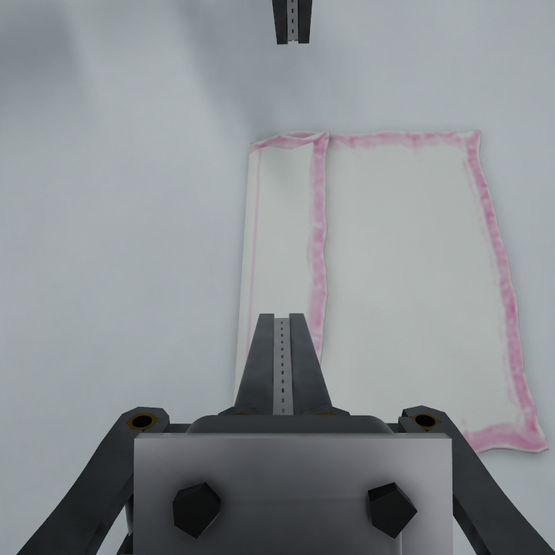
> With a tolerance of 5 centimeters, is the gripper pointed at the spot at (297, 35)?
no
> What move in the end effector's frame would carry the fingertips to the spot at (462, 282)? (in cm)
It's 11.3 centimeters to the right, 4.3 centimeters down and 16.2 centimeters forward in the gripper's frame.
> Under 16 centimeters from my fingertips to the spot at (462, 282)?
no
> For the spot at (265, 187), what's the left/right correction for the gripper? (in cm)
Maybe 1.0 centimeters to the left.
